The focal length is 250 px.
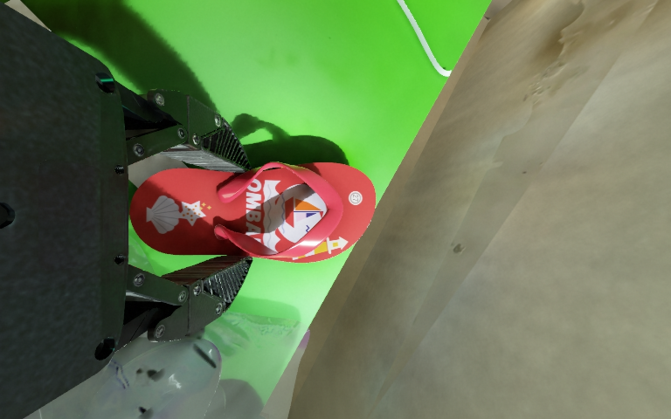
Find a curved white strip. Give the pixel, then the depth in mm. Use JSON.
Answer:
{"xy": [404, 9], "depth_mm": 247}

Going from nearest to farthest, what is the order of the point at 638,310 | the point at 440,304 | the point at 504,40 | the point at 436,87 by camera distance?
the point at 436,87, the point at 638,310, the point at 440,304, the point at 504,40

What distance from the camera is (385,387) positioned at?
65.6 centimetres

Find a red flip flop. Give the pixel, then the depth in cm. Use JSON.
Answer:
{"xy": [288, 200], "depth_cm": 18.7}

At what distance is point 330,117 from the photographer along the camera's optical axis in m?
0.228

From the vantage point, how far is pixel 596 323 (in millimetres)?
366

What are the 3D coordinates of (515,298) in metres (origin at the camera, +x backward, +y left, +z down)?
(-0.483, -0.354, 0.176)

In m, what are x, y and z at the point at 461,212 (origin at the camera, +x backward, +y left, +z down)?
(-0.749, -0.384, 0.009)

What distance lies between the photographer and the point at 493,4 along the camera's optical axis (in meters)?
1.290

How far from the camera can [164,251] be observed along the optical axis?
0.553ft

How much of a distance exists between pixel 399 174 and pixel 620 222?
84.0 centimetres

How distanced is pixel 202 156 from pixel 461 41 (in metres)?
0.293

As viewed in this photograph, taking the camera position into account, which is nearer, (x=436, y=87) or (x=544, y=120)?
(x=436, y=87)

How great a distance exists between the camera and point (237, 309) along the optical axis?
0.204m

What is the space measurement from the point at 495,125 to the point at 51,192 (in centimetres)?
101.6

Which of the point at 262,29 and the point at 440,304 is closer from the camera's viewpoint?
the point at 262,29

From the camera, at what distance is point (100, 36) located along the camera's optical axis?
7.22 inches

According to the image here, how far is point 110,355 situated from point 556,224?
25.74 inches

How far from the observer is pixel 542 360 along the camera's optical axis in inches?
15.72
